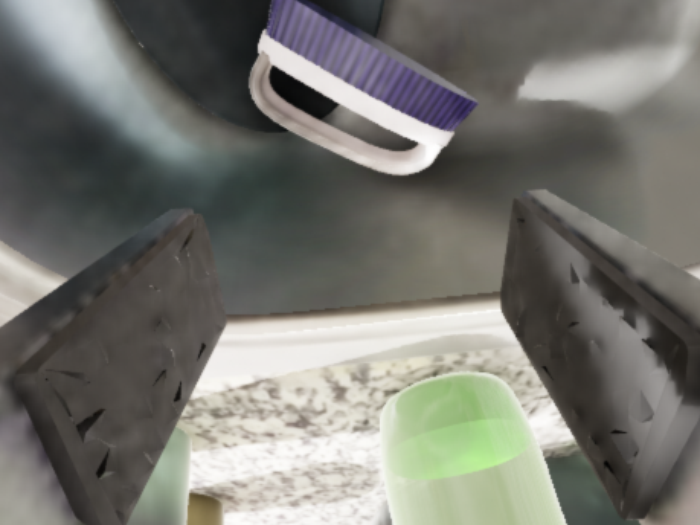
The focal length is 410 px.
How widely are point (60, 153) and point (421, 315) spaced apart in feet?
0.618

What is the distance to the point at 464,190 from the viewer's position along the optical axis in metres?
0.260

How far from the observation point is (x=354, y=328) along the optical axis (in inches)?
7.89

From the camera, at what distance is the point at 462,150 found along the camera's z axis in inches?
11.29

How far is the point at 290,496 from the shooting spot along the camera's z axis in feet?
1.118

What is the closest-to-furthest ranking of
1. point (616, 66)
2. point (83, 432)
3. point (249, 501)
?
point (83, 432) < point (616, 66) < point (249, 501)

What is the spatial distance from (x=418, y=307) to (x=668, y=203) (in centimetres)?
15.6

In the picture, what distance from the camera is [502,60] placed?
276mm

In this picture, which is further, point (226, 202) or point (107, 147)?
point (226, 202)

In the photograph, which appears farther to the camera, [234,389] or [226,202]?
[226,202]

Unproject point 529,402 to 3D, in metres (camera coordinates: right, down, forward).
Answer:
(0.117, 0.091, 0.263)

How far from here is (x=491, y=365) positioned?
0.754 feet

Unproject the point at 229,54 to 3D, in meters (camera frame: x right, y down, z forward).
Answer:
(-0.075, -0.130, 0.259)

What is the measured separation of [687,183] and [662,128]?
0.046 meters

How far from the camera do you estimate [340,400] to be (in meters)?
0.242

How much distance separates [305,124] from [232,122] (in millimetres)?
61

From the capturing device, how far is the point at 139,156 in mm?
240

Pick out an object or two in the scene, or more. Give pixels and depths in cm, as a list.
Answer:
- scrub brush [305, 38]: 21.4 cm
